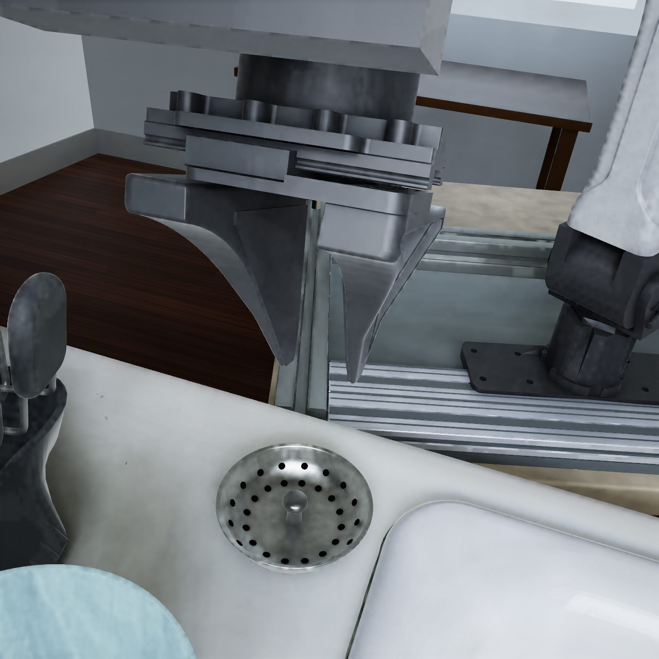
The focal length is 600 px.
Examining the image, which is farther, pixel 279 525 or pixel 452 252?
pixel 452 252

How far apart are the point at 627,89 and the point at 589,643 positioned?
31.9 centimetres

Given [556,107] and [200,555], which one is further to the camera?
[556,107]

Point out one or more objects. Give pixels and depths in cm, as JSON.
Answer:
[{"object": "sink drain strainer", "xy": [279, 488], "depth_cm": 32.9}, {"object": "wire dish rack", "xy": [37, 324], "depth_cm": 25.0}]

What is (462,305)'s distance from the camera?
25.47 inches

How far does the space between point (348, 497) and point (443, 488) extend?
0.069 metres

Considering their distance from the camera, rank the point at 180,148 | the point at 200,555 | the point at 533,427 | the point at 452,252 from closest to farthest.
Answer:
the point at 180,148
the point at 200,555
the point at 533,427
the point at 452,252

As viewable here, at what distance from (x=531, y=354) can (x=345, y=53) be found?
475mm

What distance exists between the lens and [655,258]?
0.409m

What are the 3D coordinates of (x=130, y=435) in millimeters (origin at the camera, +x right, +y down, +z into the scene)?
(-125, 66, 374)

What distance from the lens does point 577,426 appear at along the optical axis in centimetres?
47.1

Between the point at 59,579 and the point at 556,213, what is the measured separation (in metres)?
0.908

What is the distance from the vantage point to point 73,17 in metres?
0.111

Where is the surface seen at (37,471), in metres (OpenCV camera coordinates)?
(-0.142, 0.069, 0.291)

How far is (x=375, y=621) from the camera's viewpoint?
0.879 feet

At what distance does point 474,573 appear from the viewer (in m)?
0.288

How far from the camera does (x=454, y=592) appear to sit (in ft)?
0.916

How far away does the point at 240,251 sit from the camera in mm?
198
